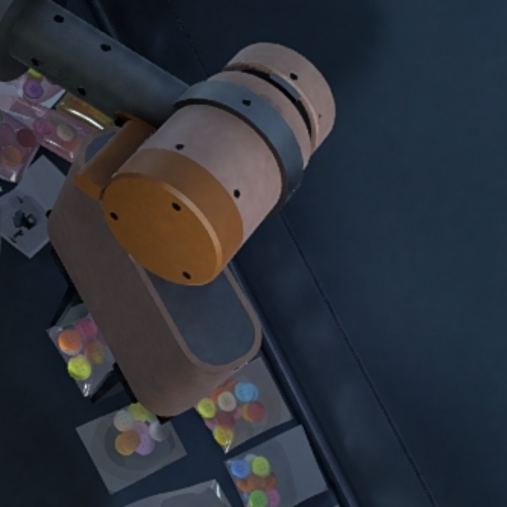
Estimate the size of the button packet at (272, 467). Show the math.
Real size ~ 5.0 cm
Opposite edges: (261, 443), (292, 506)
Size in pixels = sqrt((292 - 261)**2 + (506 - 443)**2) = 70 px
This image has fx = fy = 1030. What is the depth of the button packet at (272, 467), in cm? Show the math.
Distance from the camera = focal length * real size / size in pixels = 1030 * 5.0 / 70 = 73.6 cm
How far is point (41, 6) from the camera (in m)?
0.41
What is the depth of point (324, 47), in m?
0.65
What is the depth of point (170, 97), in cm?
40.1
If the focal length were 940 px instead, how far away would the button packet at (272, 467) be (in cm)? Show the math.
Distance from the camera = focal length * real size / size in pixels = 940 * 5.0 / 70 = 67.1 cm
